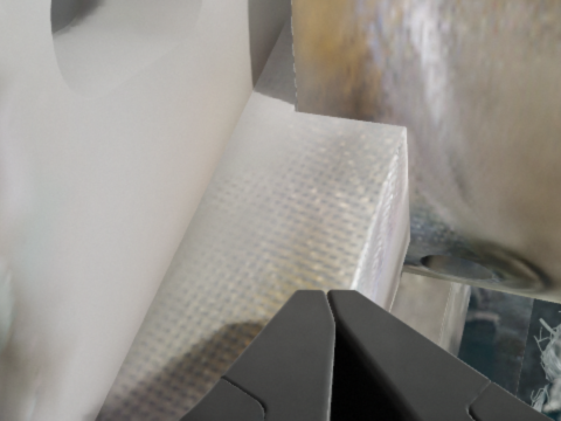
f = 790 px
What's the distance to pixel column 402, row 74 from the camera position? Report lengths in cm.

13.7 centimetres

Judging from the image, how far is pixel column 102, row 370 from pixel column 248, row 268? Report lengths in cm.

2.8 centimetres

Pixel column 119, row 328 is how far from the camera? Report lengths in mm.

119 millimetres

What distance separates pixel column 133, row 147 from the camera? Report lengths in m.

0.113 metres

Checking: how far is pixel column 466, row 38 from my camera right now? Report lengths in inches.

5.1 inches

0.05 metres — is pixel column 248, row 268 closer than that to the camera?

No

